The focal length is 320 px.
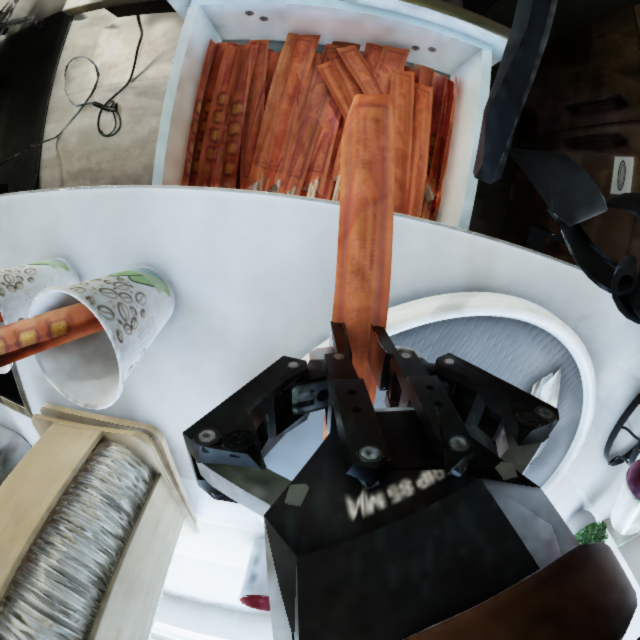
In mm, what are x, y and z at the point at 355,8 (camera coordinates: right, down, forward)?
(38, -331, 216)

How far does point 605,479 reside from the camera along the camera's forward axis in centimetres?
41.3

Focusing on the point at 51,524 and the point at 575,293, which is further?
the point at 575,293

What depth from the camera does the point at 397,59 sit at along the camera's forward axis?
28.5cm

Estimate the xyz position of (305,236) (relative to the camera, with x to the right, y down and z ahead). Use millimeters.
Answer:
(-12, -67, 248)

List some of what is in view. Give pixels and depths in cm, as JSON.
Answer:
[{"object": "paper cup", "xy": [134, 316], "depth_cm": 18.9}, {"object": "pack", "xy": [358, 190], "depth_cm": 14.1}]

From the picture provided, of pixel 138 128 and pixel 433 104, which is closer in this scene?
pixel 433 104

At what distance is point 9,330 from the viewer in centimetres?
13.5

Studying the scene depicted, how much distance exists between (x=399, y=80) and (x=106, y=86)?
1289 mm

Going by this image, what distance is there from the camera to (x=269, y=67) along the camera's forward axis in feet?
0.985

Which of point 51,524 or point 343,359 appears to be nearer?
point 343,359

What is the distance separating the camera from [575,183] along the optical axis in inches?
1.73

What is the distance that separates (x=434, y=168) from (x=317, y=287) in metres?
0.227

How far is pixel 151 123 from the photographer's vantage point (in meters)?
0.909

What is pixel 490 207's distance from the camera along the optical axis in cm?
103.6

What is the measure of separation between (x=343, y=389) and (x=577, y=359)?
322mm

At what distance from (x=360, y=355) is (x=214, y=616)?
968 millimetres

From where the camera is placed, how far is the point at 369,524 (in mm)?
60
